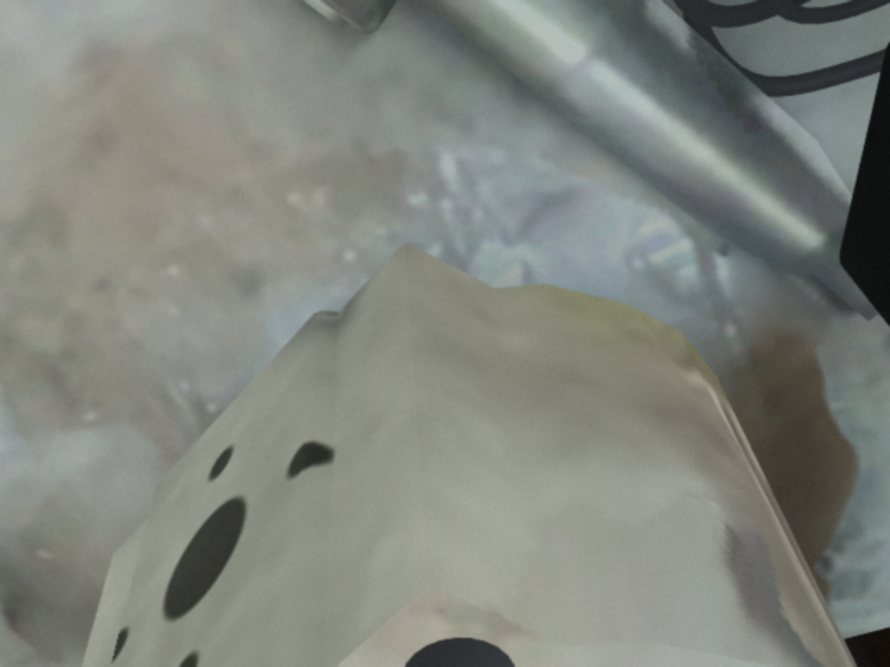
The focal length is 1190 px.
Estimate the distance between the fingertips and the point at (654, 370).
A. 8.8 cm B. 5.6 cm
A
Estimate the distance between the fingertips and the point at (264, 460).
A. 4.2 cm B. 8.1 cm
B
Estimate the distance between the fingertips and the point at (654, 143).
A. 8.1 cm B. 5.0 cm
A
